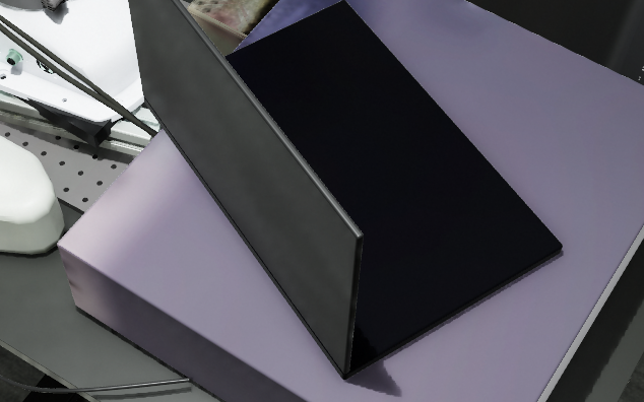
(1) From the camera's point of view, is the spot at column 492, row 37 or the purple box at column 199, row 281 farther away?
Solution: The spot at column 492, row 37
(2) What's the distance to the laptop at column 367, row 136 from the camera position? In metres, please.
Solution: 1.141 m
(3) the depth at the white case at column 17, row 203? In metres, please.
Solution: 1.163 m
(4) What's the camera depth reading for the spot at column 179, row 204? In metres, please.
Solution: 1.111 m
(5) Need the camera-distance difference: the spot at column 331, row 138 minus the spot at column 292, row 232. In metres, please.
Solution: 0.192 m
(6) Would you say the spot at column 581, row 283 lies more than 0.6 m from where the camera is?
Solution: Yes
(7) What is the depth value of the spot at column 573, row 226? In metres, please.
Solution: 1.109 m
